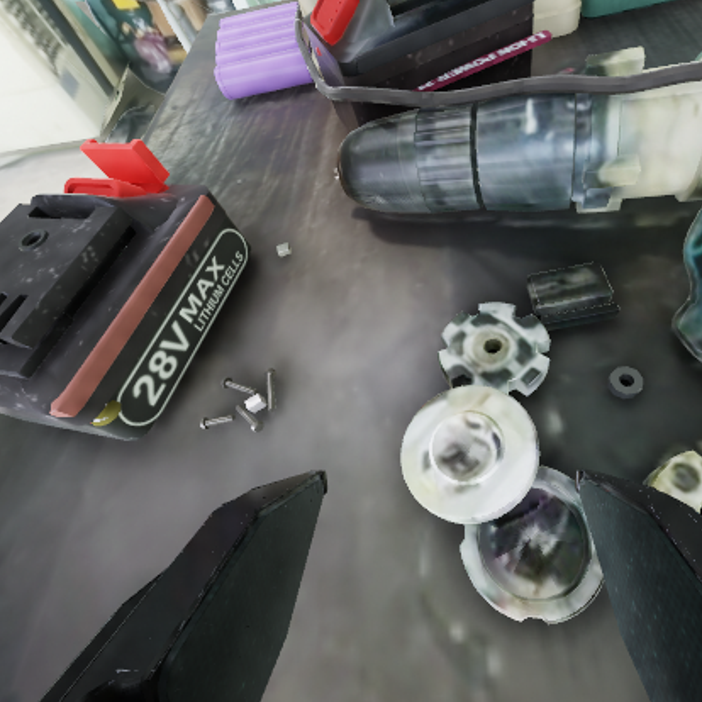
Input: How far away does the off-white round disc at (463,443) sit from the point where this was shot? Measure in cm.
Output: 12.1 centimeters.
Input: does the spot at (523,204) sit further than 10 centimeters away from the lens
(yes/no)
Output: Yes.
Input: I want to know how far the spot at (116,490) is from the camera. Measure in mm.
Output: 173 millimeters.
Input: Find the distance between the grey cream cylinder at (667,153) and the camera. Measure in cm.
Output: 11.7 centimeters.
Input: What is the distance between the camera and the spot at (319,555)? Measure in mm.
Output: 131 millimeters.
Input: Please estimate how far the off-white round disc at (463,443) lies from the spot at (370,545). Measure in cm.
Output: 4.4 centimeters.
